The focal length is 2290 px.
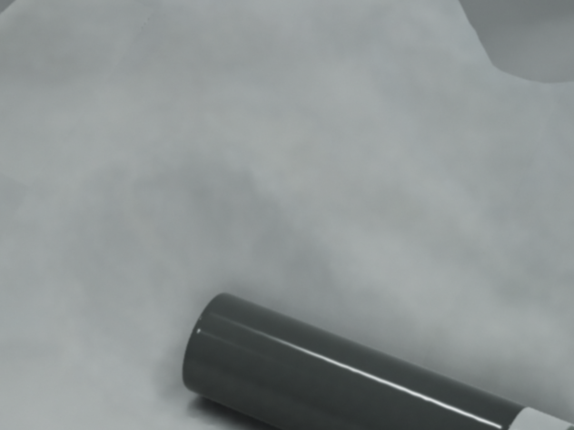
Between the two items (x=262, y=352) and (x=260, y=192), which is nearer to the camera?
(x=262, y=352)

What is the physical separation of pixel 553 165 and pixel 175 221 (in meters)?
0.055

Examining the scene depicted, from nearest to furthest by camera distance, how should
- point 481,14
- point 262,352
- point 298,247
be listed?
point 262,352
point 298,247
point 481,14

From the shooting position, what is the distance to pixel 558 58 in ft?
1.365

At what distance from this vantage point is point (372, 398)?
0.303 metres

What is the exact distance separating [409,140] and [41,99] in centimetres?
5.4

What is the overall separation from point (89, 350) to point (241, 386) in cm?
2.4

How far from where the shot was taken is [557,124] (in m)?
0.334

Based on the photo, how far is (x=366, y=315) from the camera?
324mm

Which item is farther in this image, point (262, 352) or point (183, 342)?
point (183, 342)

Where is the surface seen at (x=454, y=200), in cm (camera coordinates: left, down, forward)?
(-2.4, -0.2, 33.2)

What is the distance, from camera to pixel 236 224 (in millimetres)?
332

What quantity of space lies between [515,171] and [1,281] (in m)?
0.076

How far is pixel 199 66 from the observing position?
0.338m

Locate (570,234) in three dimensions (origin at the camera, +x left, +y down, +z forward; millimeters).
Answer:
(-41, 3, 329)

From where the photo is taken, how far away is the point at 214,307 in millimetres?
313

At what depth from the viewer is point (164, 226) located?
33.2 centimetres

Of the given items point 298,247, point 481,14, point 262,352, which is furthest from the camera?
point 481,14

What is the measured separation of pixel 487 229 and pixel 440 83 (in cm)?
2.4

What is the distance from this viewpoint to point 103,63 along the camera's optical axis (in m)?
0.339

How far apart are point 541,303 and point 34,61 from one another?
0.273ft

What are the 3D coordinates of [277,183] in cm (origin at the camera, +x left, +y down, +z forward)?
(0.1, -0.5, 33.1)

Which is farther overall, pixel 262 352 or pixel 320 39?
pixel 320 39
